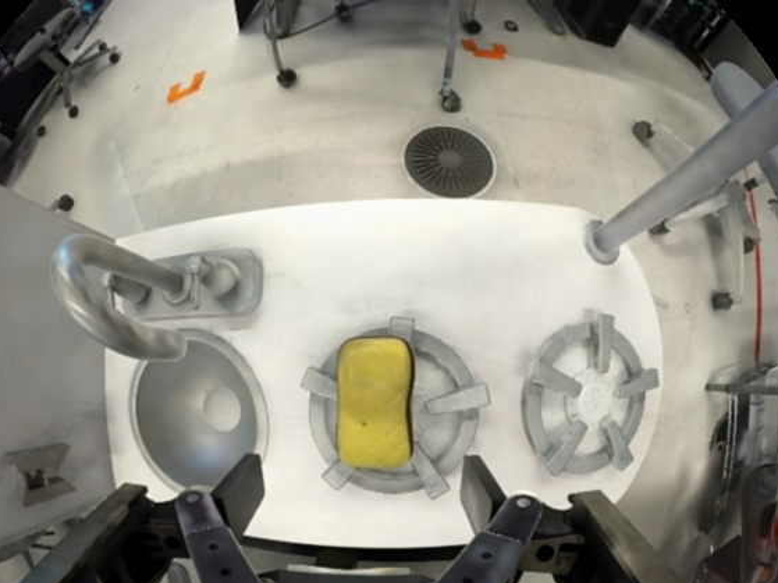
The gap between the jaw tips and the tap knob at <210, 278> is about 17 centimetres.
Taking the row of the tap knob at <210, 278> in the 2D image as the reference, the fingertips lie below it.
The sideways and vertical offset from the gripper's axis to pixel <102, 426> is 29 centimetres to the left and 5 centimetres down.
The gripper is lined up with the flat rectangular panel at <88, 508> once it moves 29 centimetres to the left and 13 centimetres down.
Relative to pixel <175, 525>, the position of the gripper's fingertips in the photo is higher.
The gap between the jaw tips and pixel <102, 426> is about 32 centimetres.
